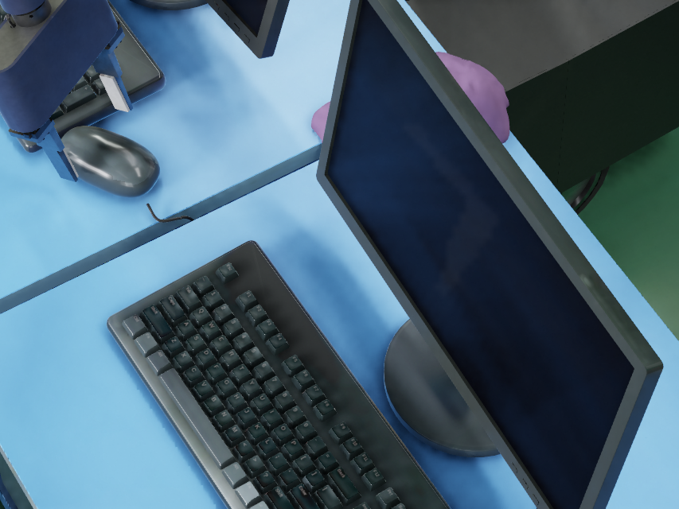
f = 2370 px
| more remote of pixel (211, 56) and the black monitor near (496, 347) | Pixel (211, 56) |
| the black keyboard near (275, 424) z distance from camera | 218 cm |
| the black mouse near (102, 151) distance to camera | 235 cm |
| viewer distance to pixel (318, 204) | 235 cm |
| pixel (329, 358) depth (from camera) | 221 cm |
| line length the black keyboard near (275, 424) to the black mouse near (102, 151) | 36 cm |
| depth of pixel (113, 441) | 220 cm |
